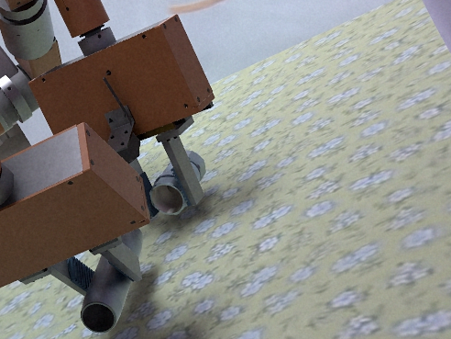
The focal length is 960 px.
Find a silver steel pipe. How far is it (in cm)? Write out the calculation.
Location: (107, 290)
Endpoints: (88, 290), (124, 304)
Span in the image = sqrt((124 - 88)^2 + (304 - 290)^2) = 39 px
Actual span: about 3.1 cm
Depth = focal length * actual span / span in the image = 960 * 3.1 / 39 = 76.3 cm
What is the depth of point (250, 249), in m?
0.822
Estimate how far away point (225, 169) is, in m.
1.024
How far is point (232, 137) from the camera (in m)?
1.103
